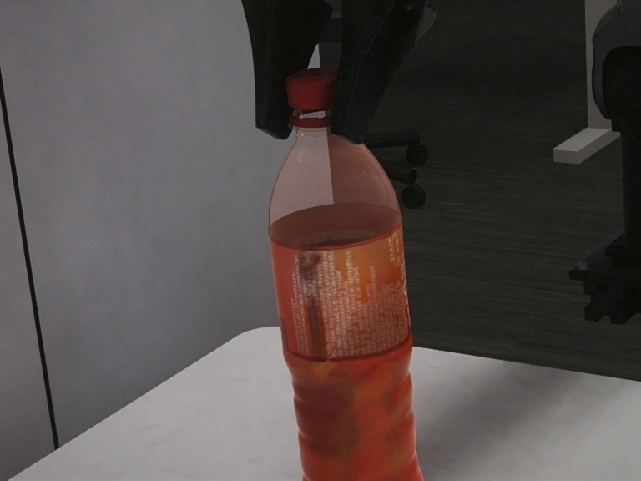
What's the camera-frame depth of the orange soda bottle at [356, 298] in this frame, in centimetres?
75.0 cm.
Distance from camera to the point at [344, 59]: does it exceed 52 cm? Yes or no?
Yes.
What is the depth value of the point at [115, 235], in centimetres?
114.9 cm.
